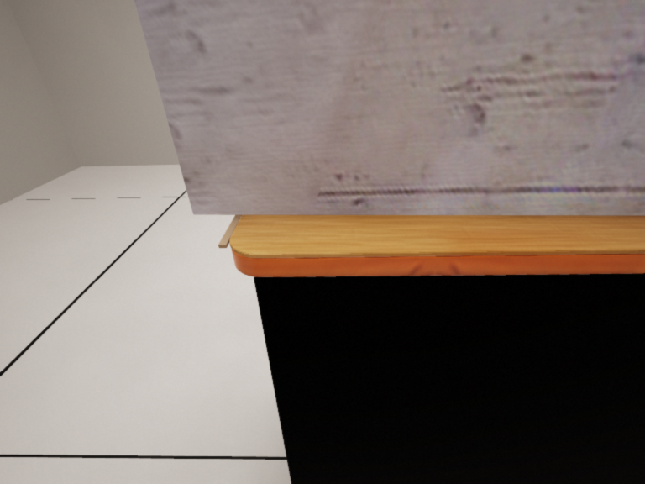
Which is nearer to us in this shot, pixel (7,474) or pixel (453,97)? Answer: Pixel (453,97), I think.
Checking: how far is pixel (312,70) from my camera right now? Give it in centimeters. Answer: Its depth is about 14.8 centimetres.
Where along the depth axis is pixel (454,233), counting from the camera? Give it in centimeters. Answer: I'd estimate 16.6 centimetres.
Tell me the distance from the viewpoint to pixel (554,157). Give it in centimeters. Answer: Depth: 16.2 centimetres.
From the viewpoint of this shot, is pixel (173,31) under 9 centimetres away? Answer: nope
For this image, determine the depth of pixel (411,139). Give it in centimeters. Answer: Estimated at 16.1 centimetres.
